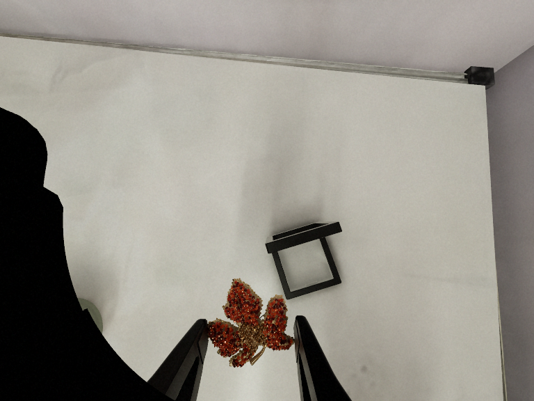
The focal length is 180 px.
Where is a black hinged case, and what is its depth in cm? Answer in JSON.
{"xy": [302, 255], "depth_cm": 22.3}
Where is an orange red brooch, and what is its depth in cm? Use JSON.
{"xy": [244, 310], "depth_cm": 9.4}
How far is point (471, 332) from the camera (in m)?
0.211
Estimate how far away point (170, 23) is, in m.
0.279
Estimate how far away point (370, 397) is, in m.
0.203
